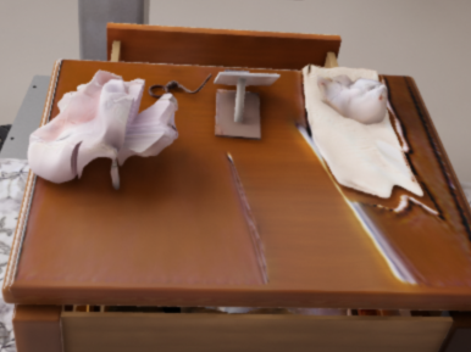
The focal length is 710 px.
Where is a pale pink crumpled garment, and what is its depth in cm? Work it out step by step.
Location: (51, 155)
Edges: (67, 92), (125, 159)
Apparent size = √((125 − 67)² + (159 − 92)²) = 89 px
Physical size ≈ 9.9 cm
Depth = focal length × physical size ÷ apparent size = 710 × 9.9 ÷ 89 = 79.0 cm
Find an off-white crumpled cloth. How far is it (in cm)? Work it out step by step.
Location: (354, 105)
Edges: (319, 93), (386, 104)
Apparent size = √((386 − 319)² + (104 − 93)²) = 68 px
Physical size ≈ 8.8 cm
Depth = focal length × physical size ÷ apparent size = 710 × 8.8 ÷ 68 = 91.9 cm
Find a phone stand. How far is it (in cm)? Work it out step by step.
Location: (234, 123)
Edges: (241, 138), (247, 70)
Apparent size = √((247 − 241)² + (138 − 70)²) = 68 px
Physical size ≈ 8.3 cm
Depth = focal length × physical size ÷ apparent size = 710 × 8.3 ÷ 68 = 86.7 cm
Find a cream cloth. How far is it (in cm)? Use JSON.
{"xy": [352, 145], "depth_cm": 85.4}
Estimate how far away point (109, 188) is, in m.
0.778
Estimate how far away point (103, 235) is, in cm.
72.4
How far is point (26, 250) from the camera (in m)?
0.700
